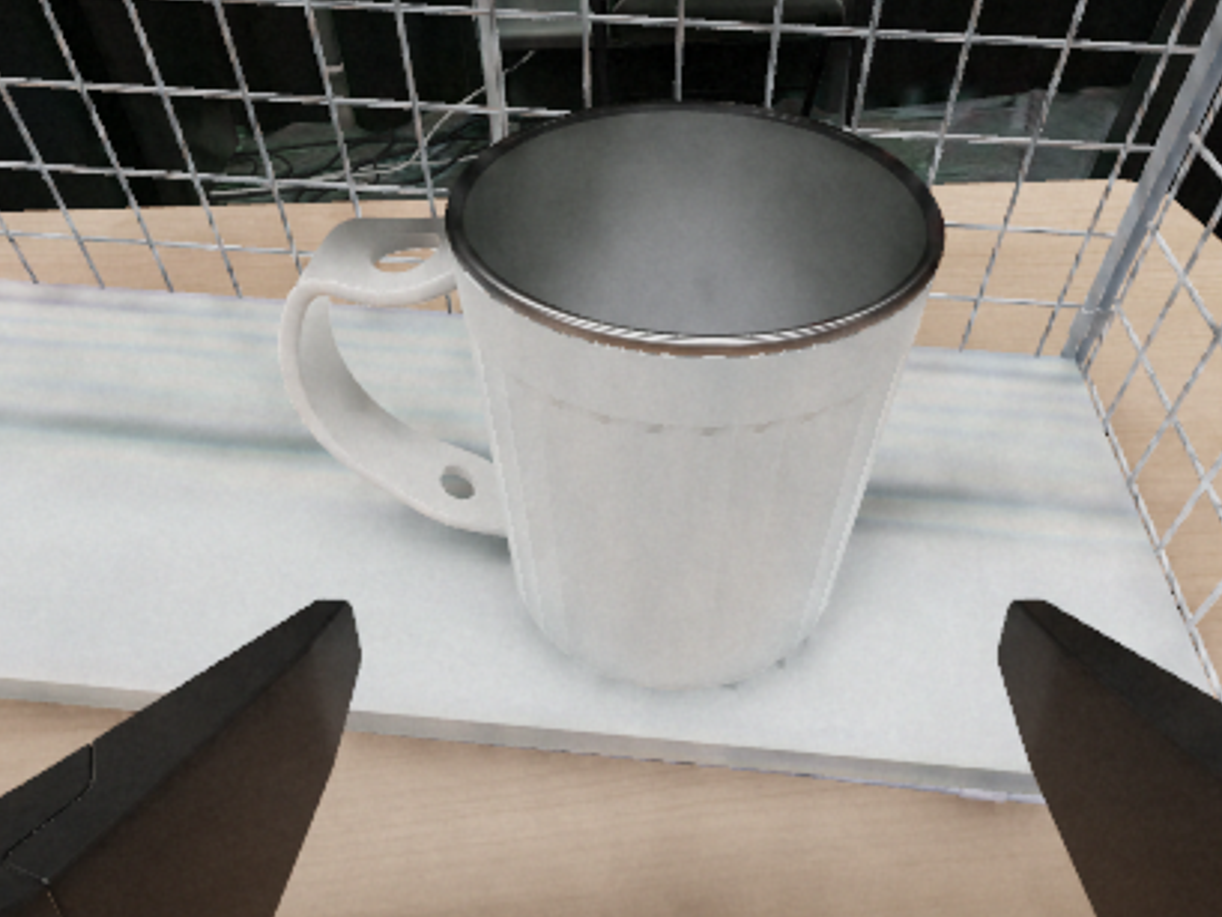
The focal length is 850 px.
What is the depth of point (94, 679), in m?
0.193
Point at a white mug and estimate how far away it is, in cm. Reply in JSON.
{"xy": [766, 279], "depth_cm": 19.5}
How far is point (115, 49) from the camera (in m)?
1.419
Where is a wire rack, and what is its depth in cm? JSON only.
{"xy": [183, 446], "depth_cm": 24.6}
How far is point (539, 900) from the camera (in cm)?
17.6
